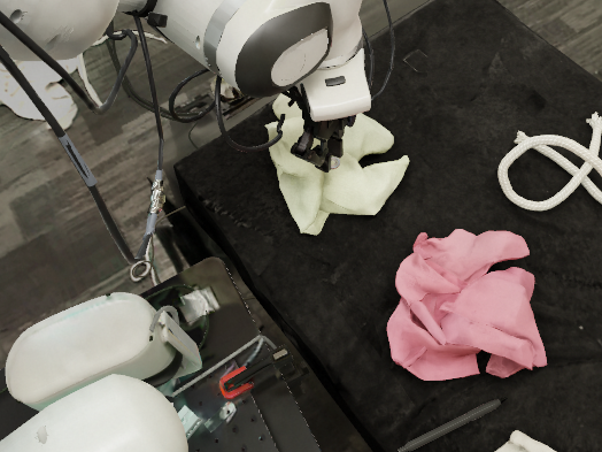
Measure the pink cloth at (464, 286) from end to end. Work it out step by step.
Actual size ≈ 19.0 cm
Endpoints: (462, 228), (468, 376)
Apparent size = sqrt((468 - 462)^2 + (376 - 228)^2) = 148 px
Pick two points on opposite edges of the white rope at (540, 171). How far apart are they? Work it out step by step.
Actual size ≈ 13.4 cm
Endpoints: (498, 181), (601, 159)
Apparent size = sqrt((601 - 498)^2 + (181 - 159)^2) = 105 px
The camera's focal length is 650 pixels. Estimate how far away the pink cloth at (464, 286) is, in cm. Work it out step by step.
Distance = focal length * actual size / apparent size = 650 * 19.0 / 148 = 83.4 cm
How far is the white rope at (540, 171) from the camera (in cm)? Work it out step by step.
Distance = focal length * actual size / apparent size = 650 * 13.4 / 105 = 83.0 cm
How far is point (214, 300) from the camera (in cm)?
92.0
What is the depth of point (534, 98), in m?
1.001
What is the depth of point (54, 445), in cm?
41.2
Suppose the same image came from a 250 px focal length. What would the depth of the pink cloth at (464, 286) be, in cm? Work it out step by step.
Distance = focal length * actual size / apparent size = 250 * 19.0 / 148 = 32.1 cm
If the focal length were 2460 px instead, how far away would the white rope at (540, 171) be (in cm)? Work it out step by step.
Distance = focal length * actual size / apparent size = 2460 * 13.4 / 105 = 313.9 cm
